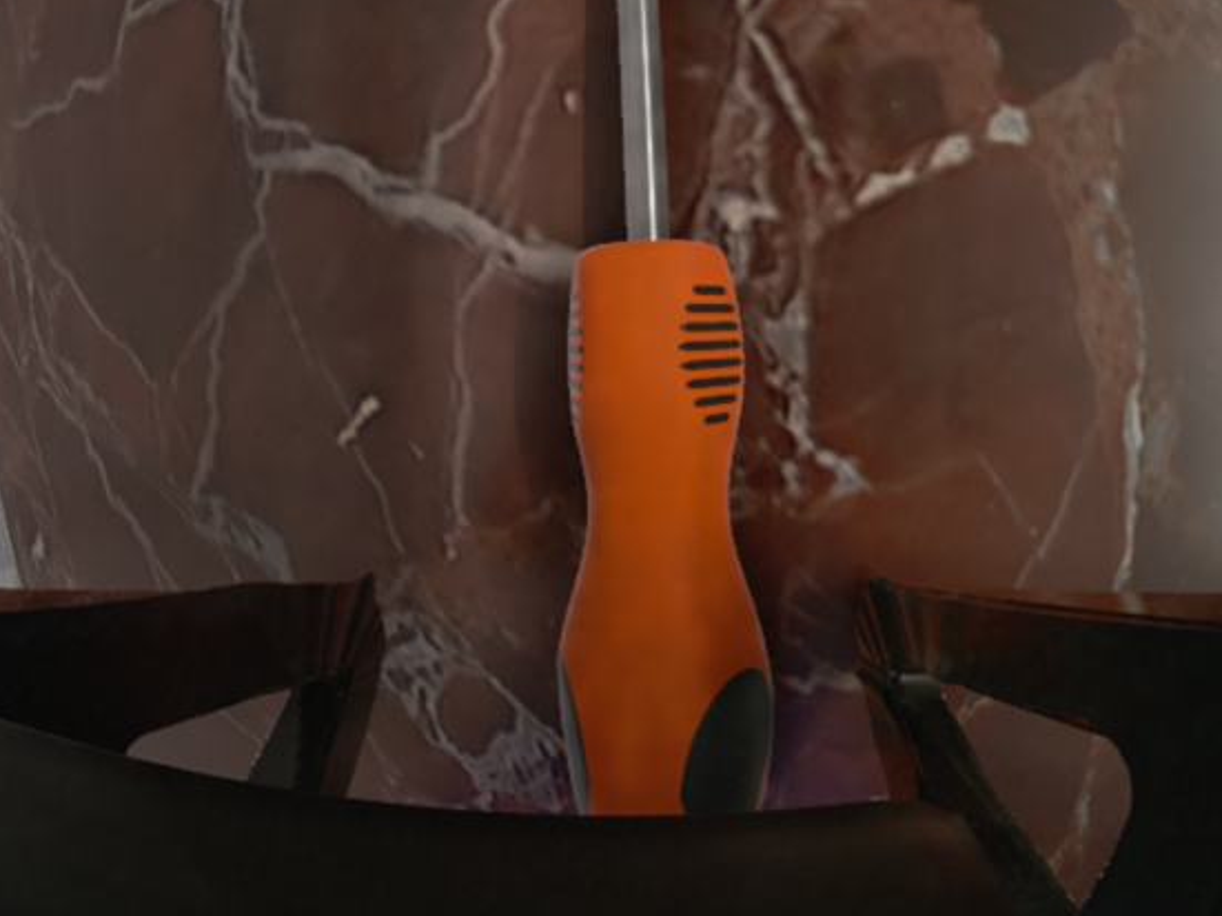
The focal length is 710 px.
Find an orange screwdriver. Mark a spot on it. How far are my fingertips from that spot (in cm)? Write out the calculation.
Where the fingertips would meet: pixel (617, 637), depth ~ 9.7 cm
Orange screwdriver: pixel (653, 653), depth ~ 8.2 cm
Forward = object depth - fingertip depth = 8.2 - 9.7 = -1.5 cm
Right of the fingertips ~ 0.4 cm
Down from the fingertips ~ -0.2 cm
Total distance = sqrt(forward**2 + right**2 + down**2) = sqrt((-1.5)**2 + 0.4**2 + (-0.2)**2) = 1.6 cm
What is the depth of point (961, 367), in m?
0.090
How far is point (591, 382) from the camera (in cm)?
8.2
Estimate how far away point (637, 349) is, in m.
0.079
